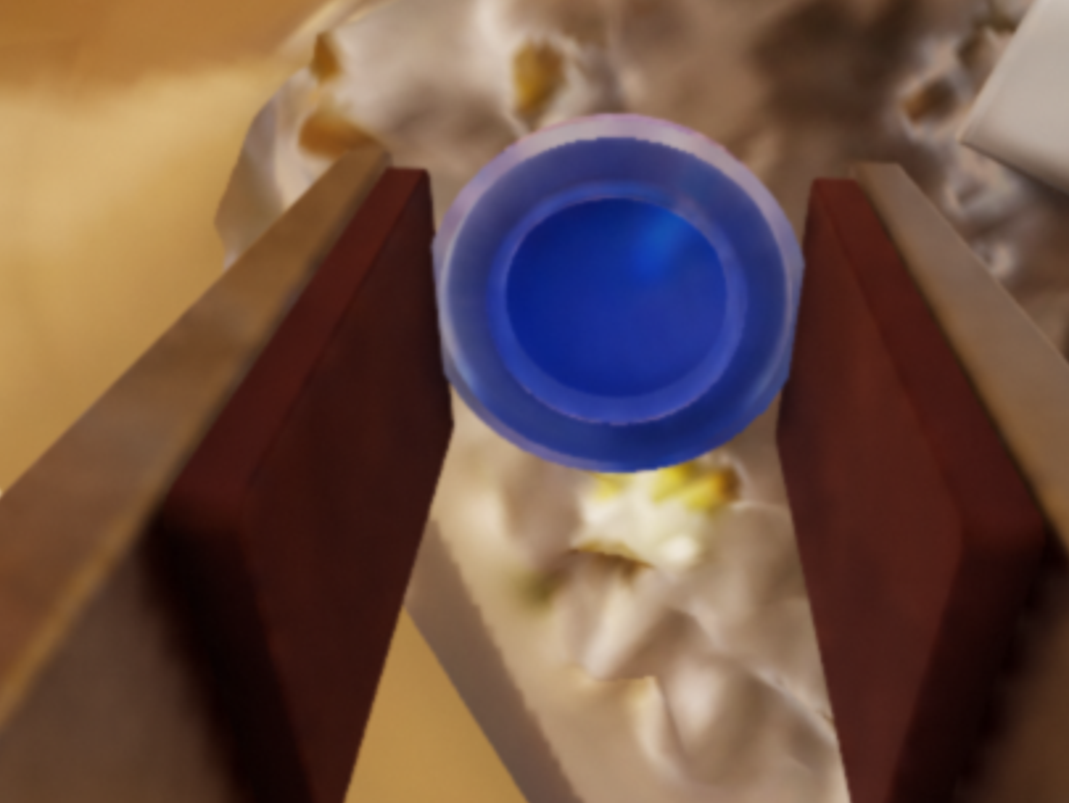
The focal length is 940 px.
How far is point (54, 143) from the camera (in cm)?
9.0
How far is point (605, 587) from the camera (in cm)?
12.2
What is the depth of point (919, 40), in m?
0.106
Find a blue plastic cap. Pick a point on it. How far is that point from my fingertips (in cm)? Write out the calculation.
Where the fingertips would meet: at (616, 312), depth ≈ 7.7 cm
Blue plastic cap: at (563, 257), depth ≈ 7.4 cm
Ahead = object depth - fingertip depth = 7.4 - 7.7 = -0.3 cm
Right of the fingertips ≈ -0.4 cm
Down from the fingertips ≈ -0.4 cm
Straight-line distance = √(ahead² + right² + down²) = √((-0.3)² + (-0.4)² + (-0.4)²) = 0.6 cm
